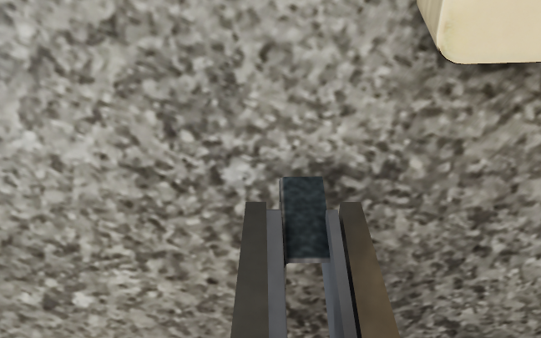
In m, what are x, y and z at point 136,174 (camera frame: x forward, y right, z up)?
(0.167, -0.037, -0.002)

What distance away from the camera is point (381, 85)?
15.0 cm

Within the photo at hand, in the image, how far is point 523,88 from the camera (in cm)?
15.2

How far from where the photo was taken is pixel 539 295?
0.204m

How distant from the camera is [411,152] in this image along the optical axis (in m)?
0.164

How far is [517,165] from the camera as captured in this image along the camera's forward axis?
6.60 inches

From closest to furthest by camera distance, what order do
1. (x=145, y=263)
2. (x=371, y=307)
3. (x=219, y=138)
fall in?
(x=371, y=307) → (x=219, y=138) → (x=145, y=263)

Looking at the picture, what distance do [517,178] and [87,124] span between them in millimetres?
119

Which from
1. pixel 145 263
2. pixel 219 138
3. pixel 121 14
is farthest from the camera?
pixel 145 263

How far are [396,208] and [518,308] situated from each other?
0.224ft

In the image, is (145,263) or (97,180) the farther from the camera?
(145,263)

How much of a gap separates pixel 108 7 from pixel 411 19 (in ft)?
0.225

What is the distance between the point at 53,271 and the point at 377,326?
0.428 ft

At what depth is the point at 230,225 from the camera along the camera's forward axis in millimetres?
181

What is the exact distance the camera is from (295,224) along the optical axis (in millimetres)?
120

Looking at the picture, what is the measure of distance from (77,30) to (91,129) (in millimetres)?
28

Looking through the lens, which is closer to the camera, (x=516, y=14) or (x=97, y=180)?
(x=516, y=14)

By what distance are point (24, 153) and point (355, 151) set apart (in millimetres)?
89

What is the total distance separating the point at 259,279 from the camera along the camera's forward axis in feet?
0.341

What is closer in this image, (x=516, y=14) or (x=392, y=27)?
(x=516, y=14)

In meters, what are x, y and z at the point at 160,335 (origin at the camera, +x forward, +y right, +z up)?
(0.216, -0.040, -0.060)

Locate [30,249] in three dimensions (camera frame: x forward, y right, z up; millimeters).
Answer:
(186, -75, -25)

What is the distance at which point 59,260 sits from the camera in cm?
19.0
